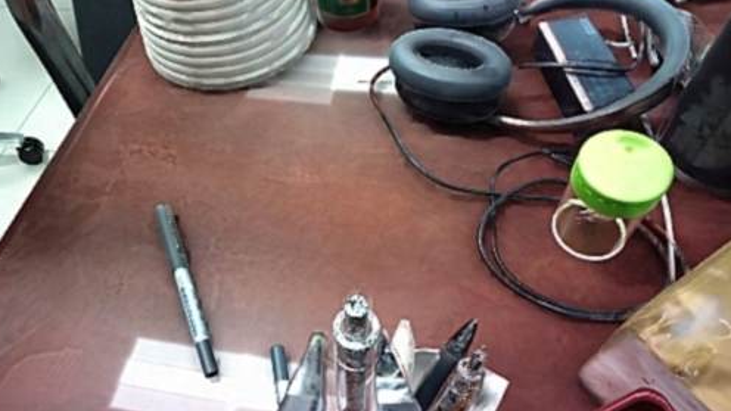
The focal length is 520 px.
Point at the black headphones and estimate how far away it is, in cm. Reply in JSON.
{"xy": [462, 64], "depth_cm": 40.8}
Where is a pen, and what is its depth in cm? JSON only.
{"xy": [355, 320], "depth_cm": 9.6}
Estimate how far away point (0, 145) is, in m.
1.298
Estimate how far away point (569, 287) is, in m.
0.333
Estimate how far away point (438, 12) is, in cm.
42.1
